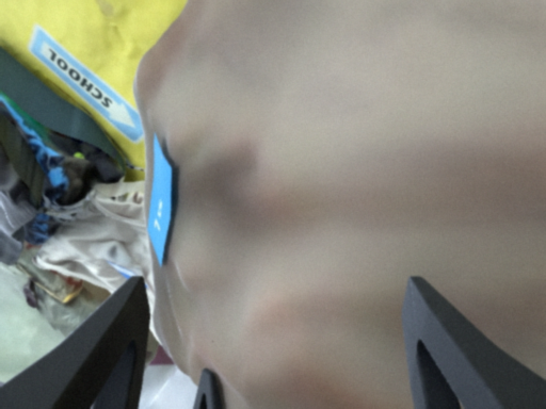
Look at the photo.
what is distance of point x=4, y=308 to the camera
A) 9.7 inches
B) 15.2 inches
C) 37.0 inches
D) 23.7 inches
C) 37.0 inches
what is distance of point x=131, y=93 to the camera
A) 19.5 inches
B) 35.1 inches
A) 19.5 inches
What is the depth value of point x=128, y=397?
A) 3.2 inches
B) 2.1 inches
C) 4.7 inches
C) 4.7 inches
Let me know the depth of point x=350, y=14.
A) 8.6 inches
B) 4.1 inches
A) 8.6 inches
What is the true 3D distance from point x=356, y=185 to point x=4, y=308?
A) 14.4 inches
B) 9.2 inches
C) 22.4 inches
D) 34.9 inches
D) 34.9 inches
